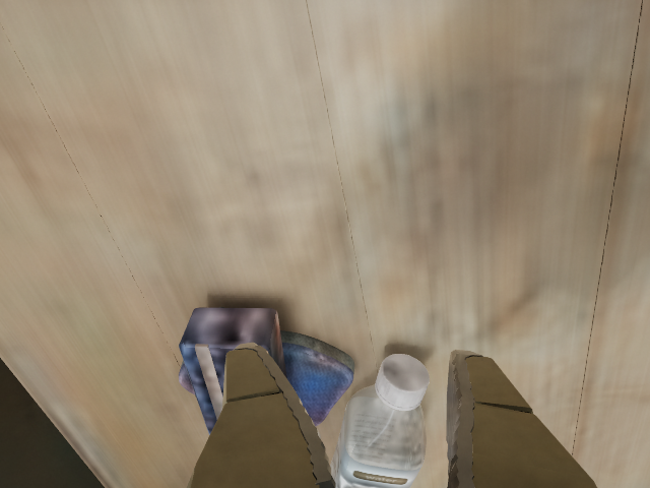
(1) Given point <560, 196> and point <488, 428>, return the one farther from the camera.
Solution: Of point <560, 196> and point <488, 428>, the one with the larger depth is point <560, 196>.
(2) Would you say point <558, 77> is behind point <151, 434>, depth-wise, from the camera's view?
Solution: No
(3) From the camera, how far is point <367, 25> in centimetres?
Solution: The camera sees point <367, 25> at a depth of 22.5 centimetres.
